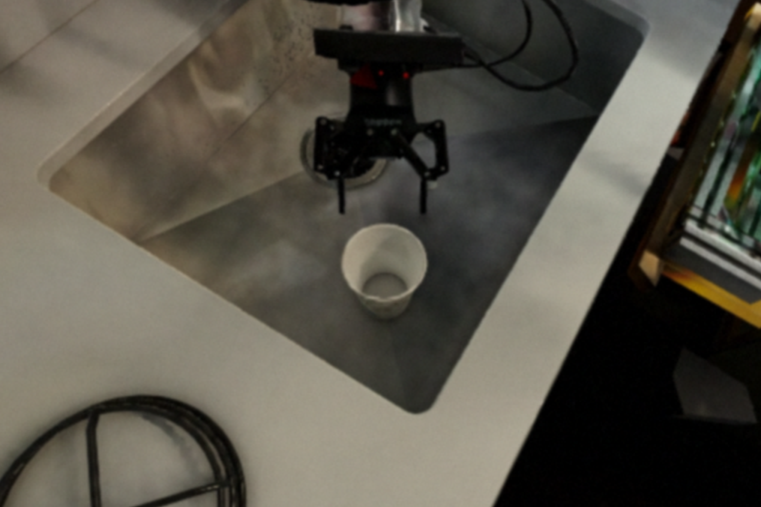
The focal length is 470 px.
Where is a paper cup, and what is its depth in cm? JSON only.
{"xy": [375, 267], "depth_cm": 58.0}
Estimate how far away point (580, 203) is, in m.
0.477
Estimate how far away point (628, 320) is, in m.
1.389
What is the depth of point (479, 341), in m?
0.415
